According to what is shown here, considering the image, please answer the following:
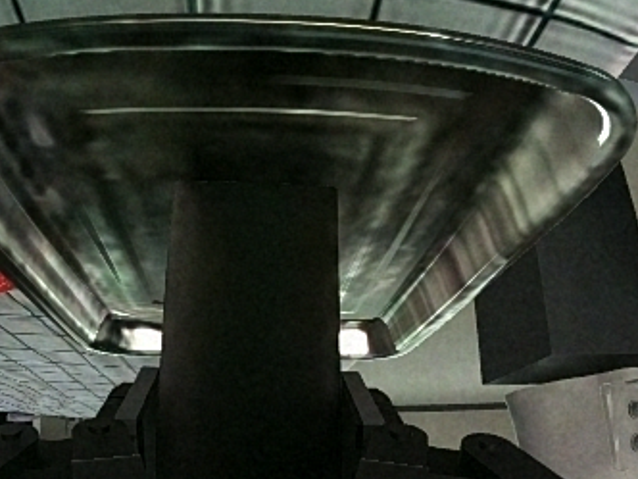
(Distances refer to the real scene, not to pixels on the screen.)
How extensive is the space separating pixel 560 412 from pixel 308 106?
0.410 meters

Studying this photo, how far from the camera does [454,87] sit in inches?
5.13

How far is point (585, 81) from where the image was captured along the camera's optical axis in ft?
0.322

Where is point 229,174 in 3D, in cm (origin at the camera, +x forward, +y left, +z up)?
(16.5, 2.7, 2.0)

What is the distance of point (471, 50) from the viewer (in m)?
0.093

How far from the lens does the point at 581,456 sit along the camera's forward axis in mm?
412

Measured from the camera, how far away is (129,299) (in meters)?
0.267

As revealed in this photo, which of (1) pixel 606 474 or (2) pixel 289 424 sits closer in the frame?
(2) pixel 289 424

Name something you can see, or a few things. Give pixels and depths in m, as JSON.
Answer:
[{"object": "tray", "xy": [389, 129], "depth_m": 0.147}, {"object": "black box", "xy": [246, 349], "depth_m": 0.136}]

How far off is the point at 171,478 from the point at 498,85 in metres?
0.125

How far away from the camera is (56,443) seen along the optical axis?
0.101 meters

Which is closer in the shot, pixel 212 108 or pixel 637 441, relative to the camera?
pixel 212 108

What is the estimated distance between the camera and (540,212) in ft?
0.500

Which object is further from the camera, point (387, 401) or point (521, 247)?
point (521, 247)

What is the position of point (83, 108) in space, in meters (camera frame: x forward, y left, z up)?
(0.130, 0.060, 0.035)

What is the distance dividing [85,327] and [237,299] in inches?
6.38

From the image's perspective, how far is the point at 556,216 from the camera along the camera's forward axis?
0.496 ft
